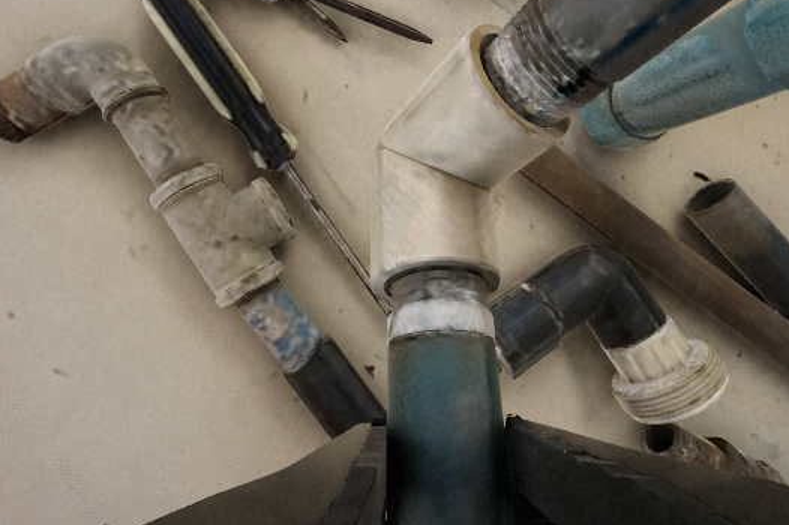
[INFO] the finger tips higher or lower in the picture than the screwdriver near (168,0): Lower
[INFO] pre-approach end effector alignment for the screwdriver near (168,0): Left: 0.10 meters; up: 0.12 meters
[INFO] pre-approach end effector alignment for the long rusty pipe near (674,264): Right: 0.13 meters; up: 0.00 meters
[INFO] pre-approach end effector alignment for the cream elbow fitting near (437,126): Left: 0.00 meters; up: 0.06 meters
